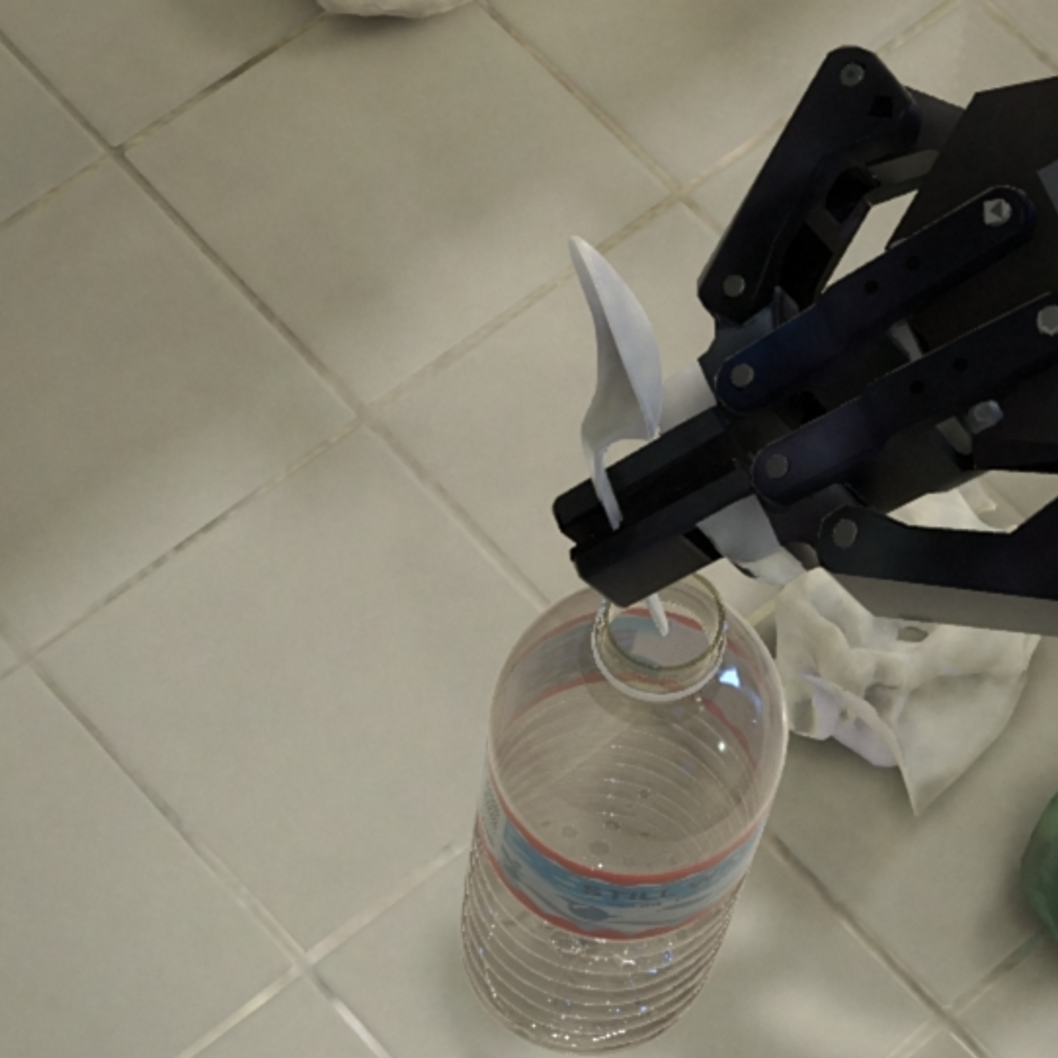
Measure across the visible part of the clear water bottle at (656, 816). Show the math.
Actual size ≈ 6.2 cm
Opposite edges: (478, 791), (760, 832)
Size in the image = √((760 - 478)² + (832 - 791)²) = 285 px
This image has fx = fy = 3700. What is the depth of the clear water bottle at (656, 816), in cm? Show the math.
Depth = focal length × actual size / size in the image = 3700 × 6.2 / 285 = 80.5 cm
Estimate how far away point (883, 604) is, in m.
0.680
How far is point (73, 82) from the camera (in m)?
1.033
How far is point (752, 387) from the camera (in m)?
0.688
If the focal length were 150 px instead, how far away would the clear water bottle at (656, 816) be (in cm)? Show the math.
Depth = focal length × actual size / size in the image = 150 × 6.2 / 285 = 3.3 cm
